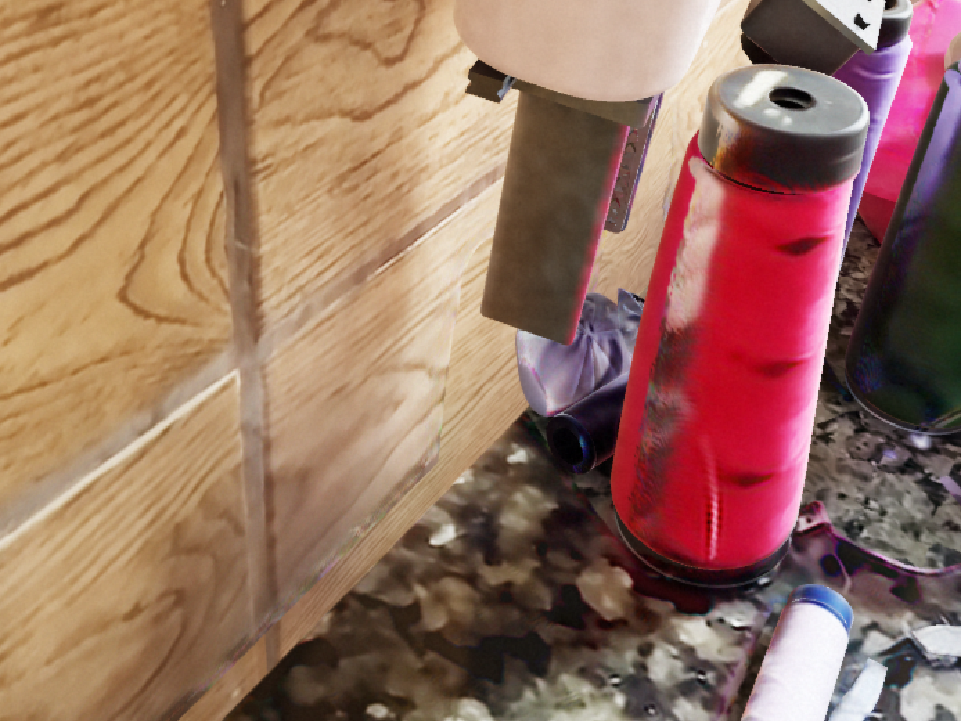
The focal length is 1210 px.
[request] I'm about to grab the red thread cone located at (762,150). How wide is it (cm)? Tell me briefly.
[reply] 4.3 cm or so.
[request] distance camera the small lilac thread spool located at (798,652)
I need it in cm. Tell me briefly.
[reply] It's roughly 27.1 cm from the lens.
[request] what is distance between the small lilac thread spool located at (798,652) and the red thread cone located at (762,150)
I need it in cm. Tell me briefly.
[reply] About 11.5 cm apart.
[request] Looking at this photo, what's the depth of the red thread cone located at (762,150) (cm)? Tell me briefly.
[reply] Estimated at 24.3 cm.
